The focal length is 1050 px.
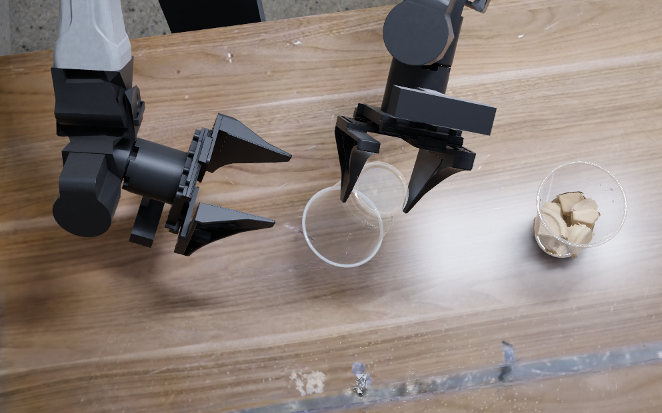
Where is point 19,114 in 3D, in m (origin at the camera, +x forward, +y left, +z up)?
(1.275, 0.379, 0.112)

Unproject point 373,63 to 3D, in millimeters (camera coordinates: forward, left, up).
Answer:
(1280, -52, 174)

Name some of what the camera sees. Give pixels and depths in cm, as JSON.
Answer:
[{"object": "clear container", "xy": [560, 180], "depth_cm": 114.3}]

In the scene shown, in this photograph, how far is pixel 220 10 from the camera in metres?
1.579

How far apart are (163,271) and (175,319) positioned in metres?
0.058

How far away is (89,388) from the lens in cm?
118.2

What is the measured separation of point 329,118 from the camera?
1.262 metres

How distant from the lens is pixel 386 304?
47.20 inches

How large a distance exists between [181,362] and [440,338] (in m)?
0.295

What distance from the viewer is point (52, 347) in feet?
3.924

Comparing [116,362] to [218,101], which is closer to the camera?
[116,362]

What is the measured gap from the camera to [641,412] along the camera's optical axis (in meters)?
1.158

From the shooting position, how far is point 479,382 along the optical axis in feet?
3.845

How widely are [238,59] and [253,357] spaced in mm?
366

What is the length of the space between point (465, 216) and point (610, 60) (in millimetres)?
268

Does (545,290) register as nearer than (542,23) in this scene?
Yes

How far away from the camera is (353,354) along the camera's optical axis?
1184 millimetres
